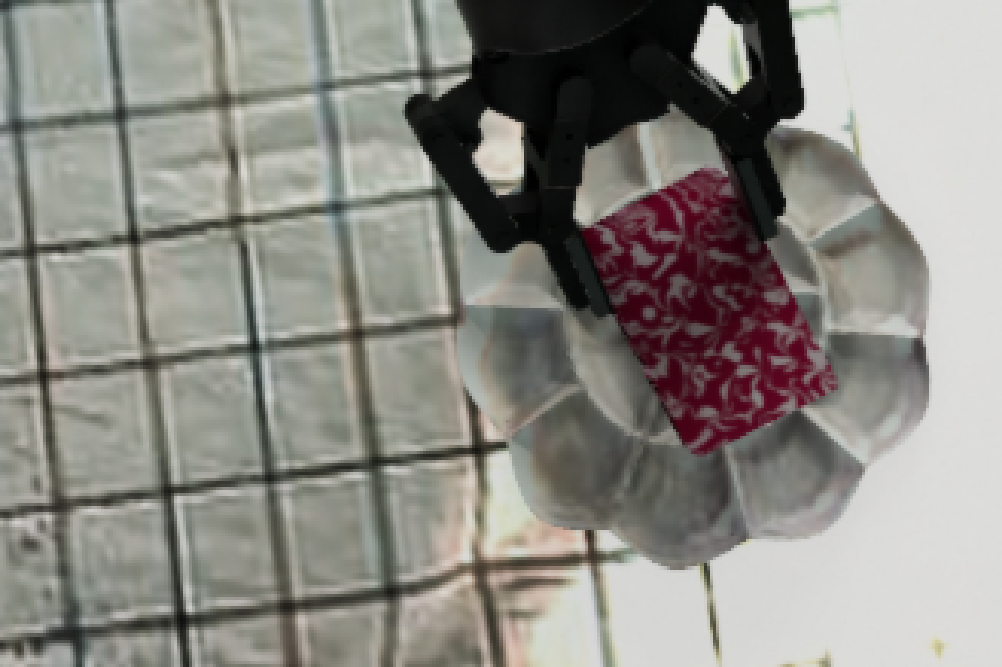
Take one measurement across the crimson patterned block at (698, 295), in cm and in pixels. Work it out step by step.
Physical size ≈ 9.2 cm
Edges: (646, 194), (764, 423)
Size in pixels = √((764 − 646)² + (423 − 194)²) = 258 px
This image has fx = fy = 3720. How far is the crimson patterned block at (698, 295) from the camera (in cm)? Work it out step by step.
Distance from the camera = focal length × physical size ÷ size in pixels = 3720 × 9.2 ÷ 258 = 132.7 cm
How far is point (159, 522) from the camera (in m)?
1.37
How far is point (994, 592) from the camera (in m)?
1.34
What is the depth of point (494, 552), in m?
1.36
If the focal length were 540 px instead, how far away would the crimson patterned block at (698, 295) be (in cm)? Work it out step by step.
Distance from the camera = focal length × physical size ÷ size in pixels = 540 × 9.2 ÷ 258 = 19.3 cm
